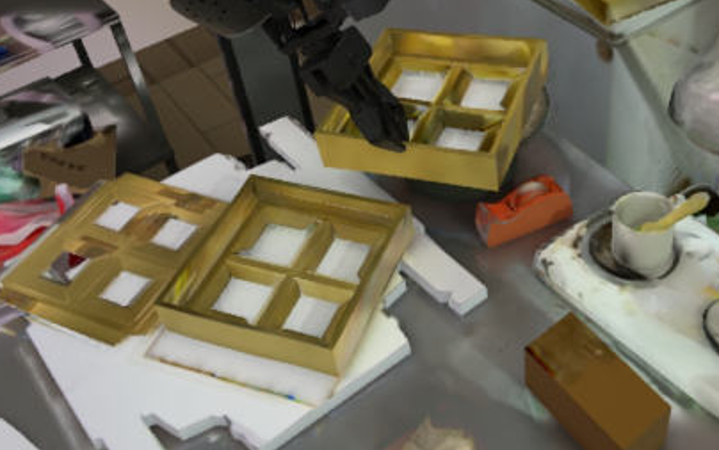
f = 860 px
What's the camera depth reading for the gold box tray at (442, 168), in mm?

Approximately 1128 millimeters

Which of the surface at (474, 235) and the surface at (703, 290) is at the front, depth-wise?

The surface at (703, 290)

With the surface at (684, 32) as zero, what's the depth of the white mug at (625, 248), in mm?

Approximately -575 millimeters

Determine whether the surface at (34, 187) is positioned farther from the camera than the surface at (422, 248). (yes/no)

Yes

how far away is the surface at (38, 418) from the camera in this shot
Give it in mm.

Approximately 1166 millimeters

